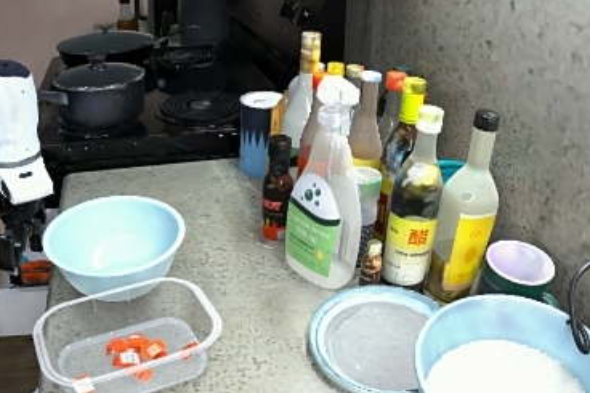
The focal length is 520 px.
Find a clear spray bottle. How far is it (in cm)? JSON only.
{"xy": [335, 210], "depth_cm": 62.7}
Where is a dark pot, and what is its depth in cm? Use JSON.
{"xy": [84, 105], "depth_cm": 98.0}
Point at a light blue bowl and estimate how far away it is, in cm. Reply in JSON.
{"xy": [443, 339], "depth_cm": 51.0}
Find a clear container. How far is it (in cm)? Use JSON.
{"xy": [103, 315], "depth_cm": 58.1}
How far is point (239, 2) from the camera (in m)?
1.461
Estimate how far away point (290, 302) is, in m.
0.660
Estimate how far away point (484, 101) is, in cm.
67.5
